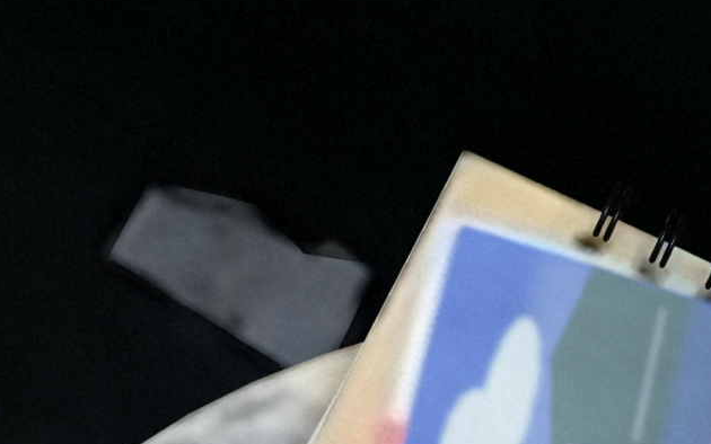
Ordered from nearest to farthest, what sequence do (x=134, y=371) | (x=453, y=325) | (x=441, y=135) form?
1. (x=453, y=325)
2. (x=134, y=371)
3. (x=441, y=135)

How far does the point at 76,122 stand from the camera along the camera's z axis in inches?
47.74

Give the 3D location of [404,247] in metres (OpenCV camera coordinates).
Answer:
(0.017, 0.009, 1.210)

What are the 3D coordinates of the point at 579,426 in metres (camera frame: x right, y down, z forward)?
(0.038, 0.035, 0.614)

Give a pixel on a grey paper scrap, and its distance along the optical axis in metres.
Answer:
(239, 287), 1.182 metres

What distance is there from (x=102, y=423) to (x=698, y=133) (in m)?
0.251

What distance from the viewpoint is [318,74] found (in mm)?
1244

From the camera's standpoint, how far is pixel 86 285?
1.176m

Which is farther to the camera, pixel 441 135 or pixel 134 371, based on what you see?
pixel 441 135

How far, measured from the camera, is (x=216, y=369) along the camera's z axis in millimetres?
1167

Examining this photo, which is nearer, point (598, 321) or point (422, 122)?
point (598, 321)

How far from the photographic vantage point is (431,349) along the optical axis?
617 mm

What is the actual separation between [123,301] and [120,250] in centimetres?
1.8

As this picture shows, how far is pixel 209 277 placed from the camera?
1182 millimetres

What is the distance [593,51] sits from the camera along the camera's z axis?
1274 mm

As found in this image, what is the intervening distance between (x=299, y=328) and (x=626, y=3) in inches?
7.74

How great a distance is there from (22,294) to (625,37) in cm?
25.0

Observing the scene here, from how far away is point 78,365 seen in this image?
115.8cm
